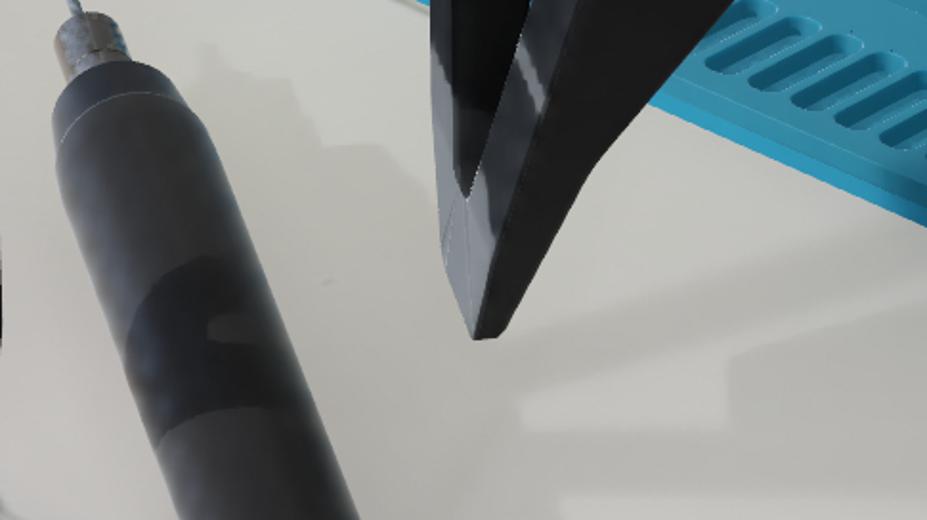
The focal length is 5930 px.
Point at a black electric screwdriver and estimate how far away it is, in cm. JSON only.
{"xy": [130, 184], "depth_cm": 63.2}
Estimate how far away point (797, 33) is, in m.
0.690
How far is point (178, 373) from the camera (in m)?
0.602
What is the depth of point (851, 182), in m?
0.664
